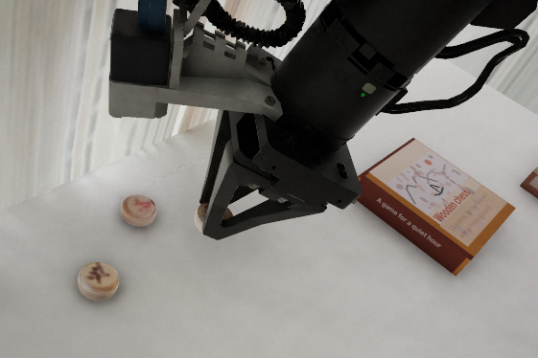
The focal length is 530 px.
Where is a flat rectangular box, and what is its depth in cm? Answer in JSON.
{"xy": [403, 191], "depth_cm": 47.6}
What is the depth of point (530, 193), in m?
0.566
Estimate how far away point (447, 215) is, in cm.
46.9
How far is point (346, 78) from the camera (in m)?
0.258
